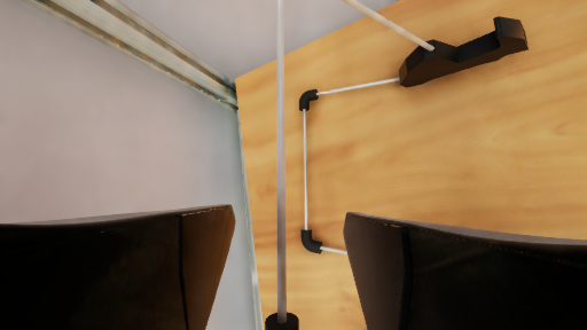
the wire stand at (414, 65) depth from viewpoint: 16.1cm
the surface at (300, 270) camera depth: 21.0cm
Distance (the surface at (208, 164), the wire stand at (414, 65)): 23.6cm
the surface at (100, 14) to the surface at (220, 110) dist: 15.5cm
